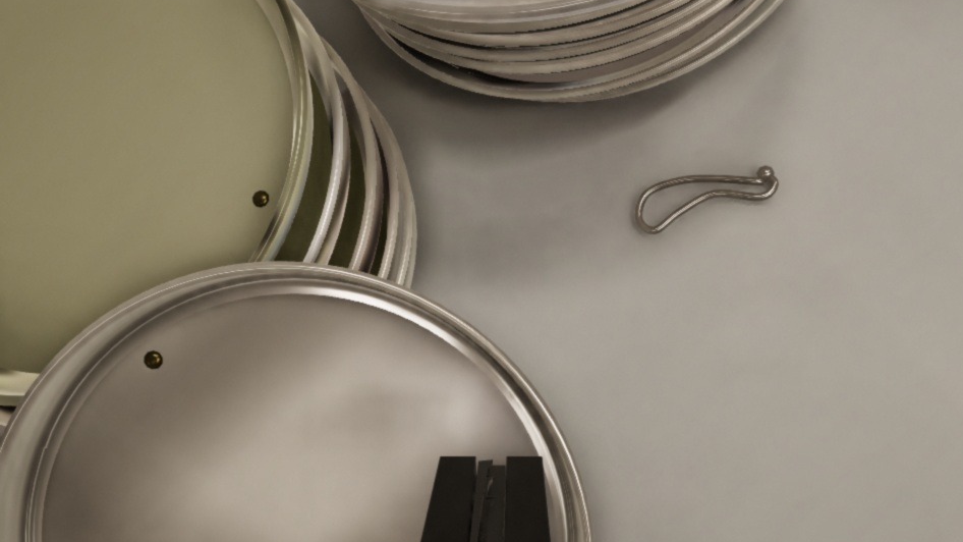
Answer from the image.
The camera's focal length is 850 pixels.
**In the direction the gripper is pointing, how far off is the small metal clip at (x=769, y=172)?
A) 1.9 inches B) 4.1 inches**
B

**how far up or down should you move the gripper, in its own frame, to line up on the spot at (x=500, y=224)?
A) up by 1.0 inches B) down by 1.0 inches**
A

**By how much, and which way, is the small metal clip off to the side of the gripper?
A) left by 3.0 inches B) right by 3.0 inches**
B

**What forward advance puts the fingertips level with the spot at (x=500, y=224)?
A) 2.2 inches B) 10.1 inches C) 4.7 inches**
C

